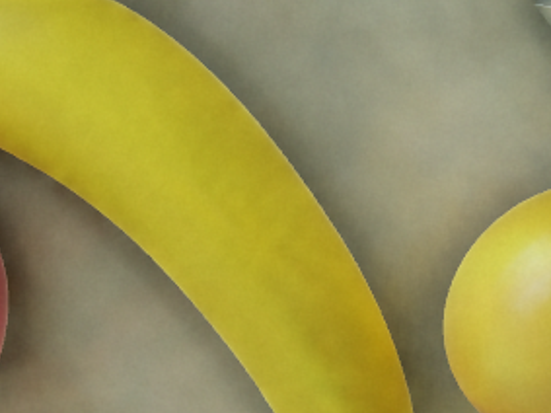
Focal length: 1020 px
camera depth of the yellow banana at (x=86, y=73): 8 in
nearest to cam (point (x=51, y=115)|point (x=193, y=14)): point (x=51, y=115)
which farther point (x=339, y=113) or point (x=78, y=0): point (x=339, y=113)
point (x=22, y=314) observed depth: 10 in
point (x=526, y=139) camera range: 10 in
dist the yellow banana at (x=86, y=73) to point (x=526, y=139): 4 in
point (x=22, y=314) → point (x=193, y=14) length: 3 in
dist point (x=339, y=113) to point (x=51, y=115): 3 in
